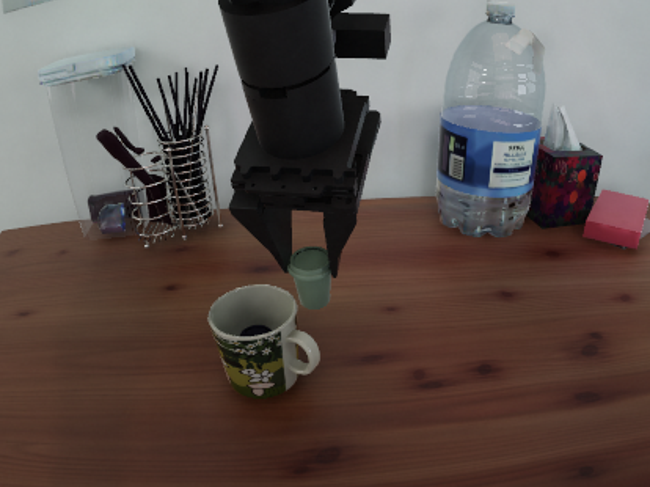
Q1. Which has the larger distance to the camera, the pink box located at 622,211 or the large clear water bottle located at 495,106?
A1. pink box

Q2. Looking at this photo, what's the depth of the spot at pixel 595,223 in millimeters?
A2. 678

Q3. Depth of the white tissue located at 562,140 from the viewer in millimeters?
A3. 717

